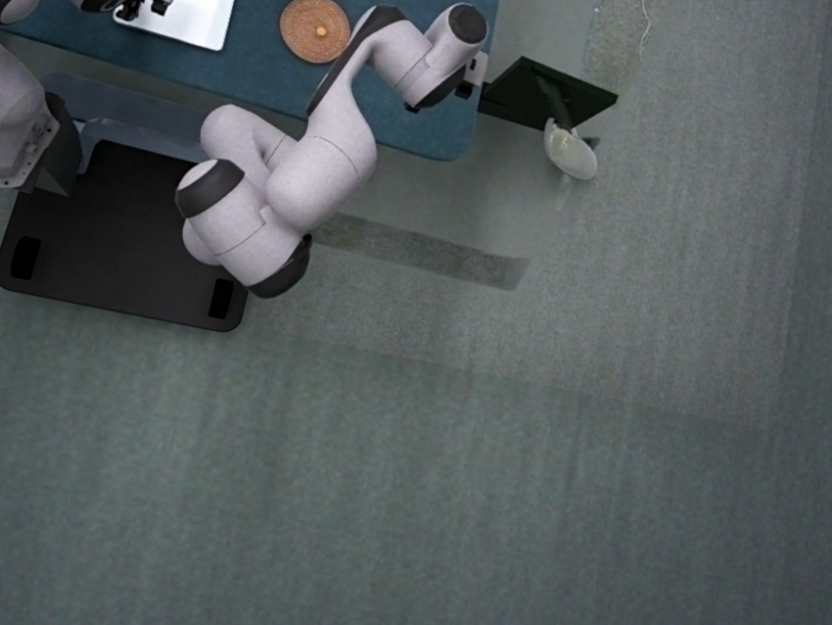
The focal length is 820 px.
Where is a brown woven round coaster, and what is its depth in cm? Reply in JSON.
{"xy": [302, 34], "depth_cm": 186.6}
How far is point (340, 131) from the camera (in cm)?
116.9
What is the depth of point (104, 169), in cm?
232.8
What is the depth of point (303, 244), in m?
1.192
